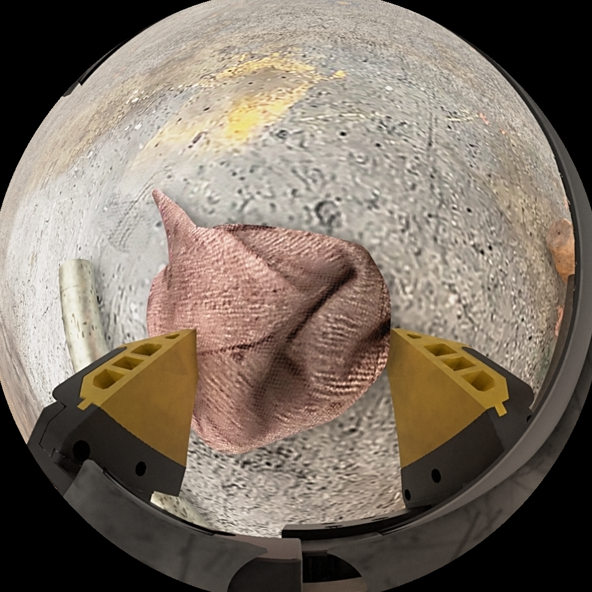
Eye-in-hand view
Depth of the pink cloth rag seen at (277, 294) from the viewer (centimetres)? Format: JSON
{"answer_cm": 8.3}
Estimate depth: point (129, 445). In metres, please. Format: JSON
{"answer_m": 0.038}
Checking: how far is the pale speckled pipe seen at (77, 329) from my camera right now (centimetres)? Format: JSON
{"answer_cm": 8.8}
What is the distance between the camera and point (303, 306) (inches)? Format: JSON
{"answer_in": 3.1}
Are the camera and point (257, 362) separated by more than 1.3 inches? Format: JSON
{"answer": true}
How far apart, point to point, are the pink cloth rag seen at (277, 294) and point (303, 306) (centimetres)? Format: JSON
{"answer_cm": 1.2}
